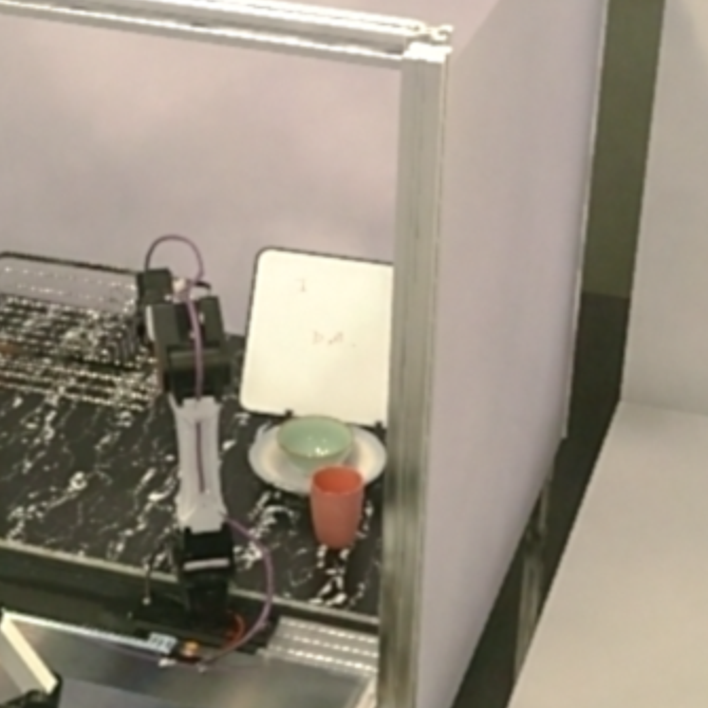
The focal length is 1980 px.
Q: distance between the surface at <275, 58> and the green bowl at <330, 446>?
As the crow flies, the surface at <275, 58> to the green bowl at <330, 446> is 0.64 m.
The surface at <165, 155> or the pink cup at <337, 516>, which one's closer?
Of the pink cup at <337, 516> and the surface at <165, 155>, the one in front from the camera's view is the pink cup at <337, 516>.
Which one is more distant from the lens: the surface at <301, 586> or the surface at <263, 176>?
Of the surface at <301, 586> and the surface at <263, 176>, the camera is farther from the surface at <263, 176>.
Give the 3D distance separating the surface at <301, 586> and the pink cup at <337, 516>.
The distance from the surface at <301, 586> to the pink cup at <337, 516> is 0.12 m.
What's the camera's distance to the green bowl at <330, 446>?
The distance between the camera and the green bowl at <330, 446> comes out to 3.11 m.
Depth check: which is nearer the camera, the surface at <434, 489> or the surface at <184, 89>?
Of the surface at <434, 489> and the surface at <184, 89>, the one in front from the camera's view is the surface at <434, 489>.
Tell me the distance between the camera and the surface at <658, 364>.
From the viewpoint of this photo, the surface at <658, 364> is 3.29 m away.
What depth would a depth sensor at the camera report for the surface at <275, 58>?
By my estimate, the surface at <275, 58> is 3.23 m from the camera.
